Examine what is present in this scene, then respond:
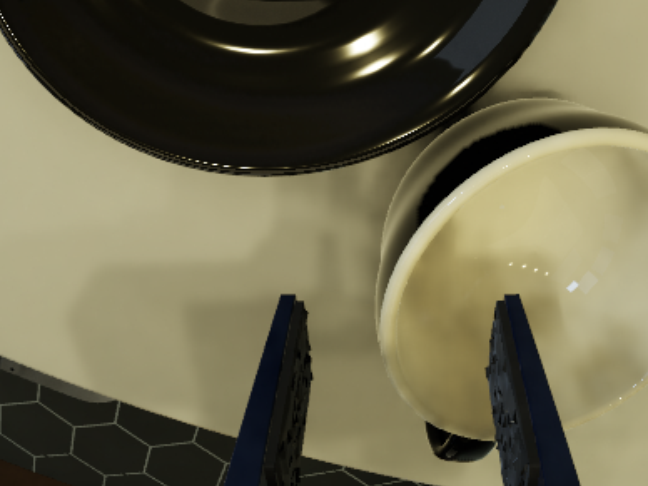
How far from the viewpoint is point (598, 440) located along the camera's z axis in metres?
0.30

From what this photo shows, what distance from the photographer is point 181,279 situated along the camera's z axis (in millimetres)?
230

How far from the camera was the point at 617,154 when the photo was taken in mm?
186

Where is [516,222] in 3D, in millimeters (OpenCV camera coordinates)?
(67, -7, 218)

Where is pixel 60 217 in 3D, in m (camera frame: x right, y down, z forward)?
(-0.092, -0.007, 0.213)

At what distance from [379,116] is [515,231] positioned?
0.08 meters

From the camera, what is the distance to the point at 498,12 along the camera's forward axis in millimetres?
155

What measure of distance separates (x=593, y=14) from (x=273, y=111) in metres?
0.11

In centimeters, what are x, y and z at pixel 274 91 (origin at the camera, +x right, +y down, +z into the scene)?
(-1.3, -4.0, 16.9)

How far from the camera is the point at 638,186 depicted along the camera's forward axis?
0.19 meters

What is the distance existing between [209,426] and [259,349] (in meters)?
0.05

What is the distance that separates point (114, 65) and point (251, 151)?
4.3cm

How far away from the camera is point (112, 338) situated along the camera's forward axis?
0.795 ft

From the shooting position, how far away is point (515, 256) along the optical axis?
223 millimetres

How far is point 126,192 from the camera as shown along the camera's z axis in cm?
21.0

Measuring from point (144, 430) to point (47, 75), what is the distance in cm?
152.3

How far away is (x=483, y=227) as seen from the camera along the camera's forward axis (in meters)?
0.22
